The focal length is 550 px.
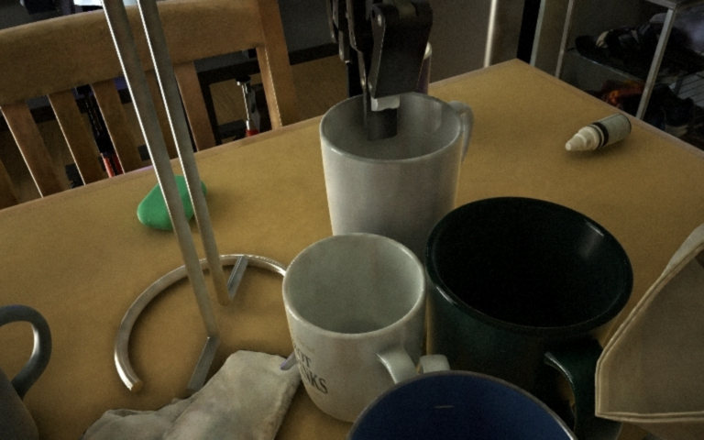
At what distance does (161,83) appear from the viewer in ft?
0.90

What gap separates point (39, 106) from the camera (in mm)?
635

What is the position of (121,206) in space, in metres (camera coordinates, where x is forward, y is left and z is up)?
(0.489, 0.206, 0.012)

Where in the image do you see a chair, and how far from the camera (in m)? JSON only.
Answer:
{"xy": [36, 69], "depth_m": 0.560}

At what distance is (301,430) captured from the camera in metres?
0.31

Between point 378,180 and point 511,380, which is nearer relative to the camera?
point 511,380

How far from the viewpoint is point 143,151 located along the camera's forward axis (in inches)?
73.12

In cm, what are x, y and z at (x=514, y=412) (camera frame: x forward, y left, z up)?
(23.7, -7.1, -8.3)

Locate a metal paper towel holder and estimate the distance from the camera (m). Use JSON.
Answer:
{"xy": [131, 52], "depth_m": 0.233}

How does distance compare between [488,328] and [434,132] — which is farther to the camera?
[434,132]

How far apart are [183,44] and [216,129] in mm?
235

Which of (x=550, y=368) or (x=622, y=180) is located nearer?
(x=550, y=368)

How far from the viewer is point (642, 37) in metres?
1.46

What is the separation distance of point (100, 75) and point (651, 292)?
1.877ft

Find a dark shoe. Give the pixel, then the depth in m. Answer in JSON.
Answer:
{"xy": [632, 65], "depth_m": 1.437}

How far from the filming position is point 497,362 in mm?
271

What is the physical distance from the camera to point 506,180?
0.49 metres

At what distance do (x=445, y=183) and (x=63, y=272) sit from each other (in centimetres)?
30.3

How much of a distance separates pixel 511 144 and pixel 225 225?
28.6cm

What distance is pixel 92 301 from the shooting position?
40.1 centimetres

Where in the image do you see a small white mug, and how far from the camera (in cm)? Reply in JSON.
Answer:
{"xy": [377, 286], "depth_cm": 33.9}
